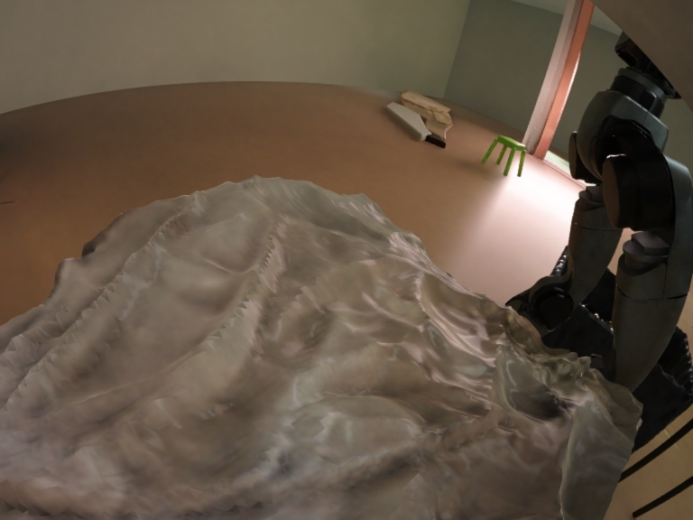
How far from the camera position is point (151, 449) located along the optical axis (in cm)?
12.2

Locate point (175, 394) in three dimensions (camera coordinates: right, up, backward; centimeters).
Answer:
(-8.2, -6.5, -14.4)

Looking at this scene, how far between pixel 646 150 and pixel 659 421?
76.1cm

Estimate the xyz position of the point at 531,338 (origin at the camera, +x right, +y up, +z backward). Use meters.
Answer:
(0.228, -0.097, -0.375)

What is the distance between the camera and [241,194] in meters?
0.298

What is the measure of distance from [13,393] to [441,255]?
1370 mm

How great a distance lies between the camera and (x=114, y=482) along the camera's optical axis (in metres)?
0.104

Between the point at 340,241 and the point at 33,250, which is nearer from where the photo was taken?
the point at 340,241

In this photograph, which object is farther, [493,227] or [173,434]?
[493,227]

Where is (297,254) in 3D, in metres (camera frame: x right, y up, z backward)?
(-0.040, 0.005, -0.281)

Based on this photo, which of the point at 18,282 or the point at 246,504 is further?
the point at 18,282

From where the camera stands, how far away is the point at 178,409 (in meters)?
0.142

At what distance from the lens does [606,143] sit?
0.338 meters

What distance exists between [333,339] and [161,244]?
139mm

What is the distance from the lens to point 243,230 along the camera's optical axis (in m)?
0.270

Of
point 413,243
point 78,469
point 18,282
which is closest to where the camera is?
point 78,469

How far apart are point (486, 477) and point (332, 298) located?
0.173 meters

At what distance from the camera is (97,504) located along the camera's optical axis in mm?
95

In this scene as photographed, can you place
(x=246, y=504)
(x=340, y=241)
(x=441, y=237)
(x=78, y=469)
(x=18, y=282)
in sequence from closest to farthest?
(x=78, y=469) → (x=246, y=504) → (x=340, y=241) → (x=18, y=282) → (x=441, y=237)

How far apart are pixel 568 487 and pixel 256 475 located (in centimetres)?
23.7

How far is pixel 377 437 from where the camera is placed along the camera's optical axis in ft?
0.563

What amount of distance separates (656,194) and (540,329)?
448mm

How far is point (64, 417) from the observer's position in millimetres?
115
